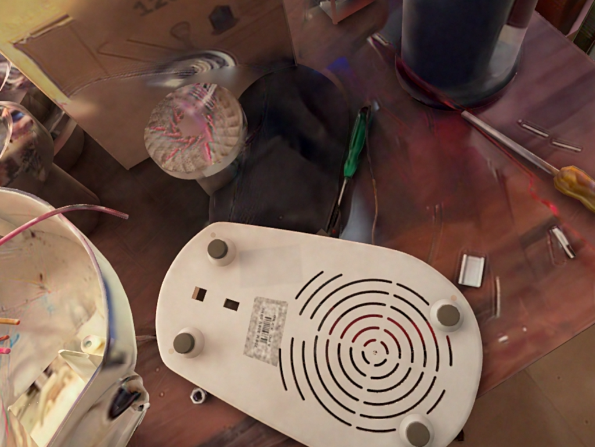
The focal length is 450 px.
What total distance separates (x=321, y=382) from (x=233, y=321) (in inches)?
3.61

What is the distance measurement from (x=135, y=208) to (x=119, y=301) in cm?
28.1

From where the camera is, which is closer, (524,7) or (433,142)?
(524,7)

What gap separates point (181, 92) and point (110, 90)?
0.213 feet

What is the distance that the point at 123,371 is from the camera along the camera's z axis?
0.213m

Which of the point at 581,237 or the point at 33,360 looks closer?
the point at 33,360

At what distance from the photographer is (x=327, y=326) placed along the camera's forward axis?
1.233ft

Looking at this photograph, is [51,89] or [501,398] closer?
[51,89]

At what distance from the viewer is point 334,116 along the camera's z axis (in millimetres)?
450

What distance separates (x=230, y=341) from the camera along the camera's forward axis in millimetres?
384

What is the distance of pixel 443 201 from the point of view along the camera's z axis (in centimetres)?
42.6

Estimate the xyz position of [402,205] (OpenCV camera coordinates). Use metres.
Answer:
(0.101, -0.018, 0.432)

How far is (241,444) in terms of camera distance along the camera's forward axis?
37.8 cm

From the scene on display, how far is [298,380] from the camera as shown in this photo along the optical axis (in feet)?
1.211

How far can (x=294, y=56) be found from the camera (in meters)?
0.487

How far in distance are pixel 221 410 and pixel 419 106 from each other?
351 millimetres

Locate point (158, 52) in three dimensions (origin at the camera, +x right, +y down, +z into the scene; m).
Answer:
(-0.122, -0.150, 0.396)
